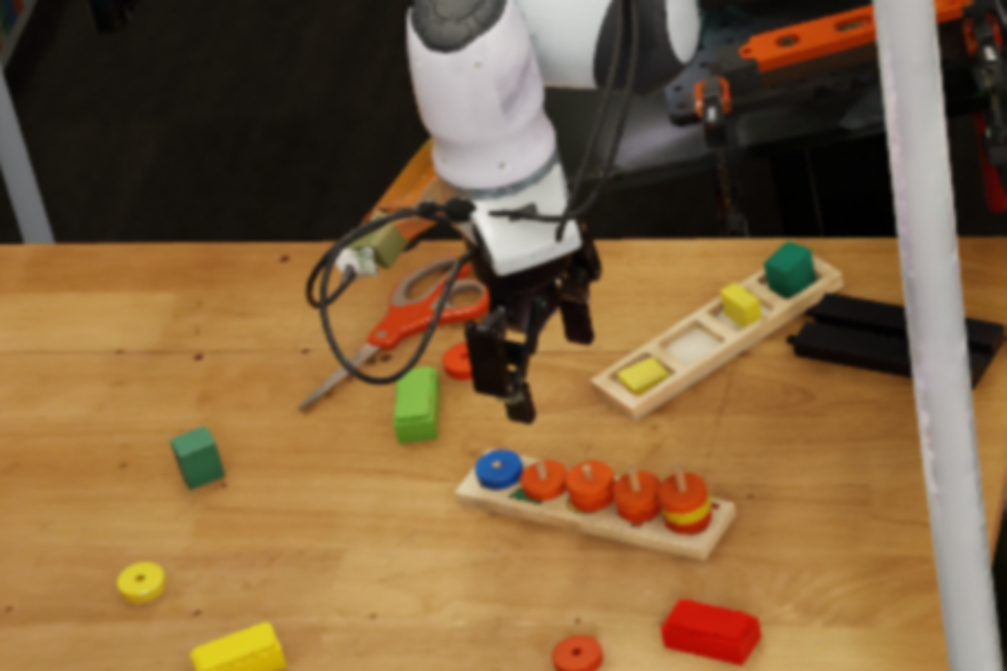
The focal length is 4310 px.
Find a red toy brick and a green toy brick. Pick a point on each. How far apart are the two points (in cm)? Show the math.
Red toy brick: at (736, 629), depth ≈ 307.5 cm
Green toy brick: at (419, 409), depth ≈ 333.5 cm
Gap across the image ≈ 27.6 cm
Depth gap = 333.5 - 307.5 = 26.0 cm
Total distance = sqrt(gap across the image^2 + depth gap^2) = sqrt(27.6^2 + 26.0^2) = 37.9 cm
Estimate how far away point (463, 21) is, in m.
2.939
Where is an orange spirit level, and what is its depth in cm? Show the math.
Pixel: (774, 61)
Edge pixels: (793, 25), (807, 77)
Apparent size = sqrt((807 - 793)^2 + (77 - 25)^2) = 54 px
Real size ≈ 4.6 cm
Distance from the camera = focal length * real size / apparent size = 4310 * 4.6 / 54 = 367.1 cm
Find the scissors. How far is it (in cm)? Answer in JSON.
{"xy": [396, 329], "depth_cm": 344.1}
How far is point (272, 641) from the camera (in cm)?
316.5
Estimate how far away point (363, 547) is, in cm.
326.2
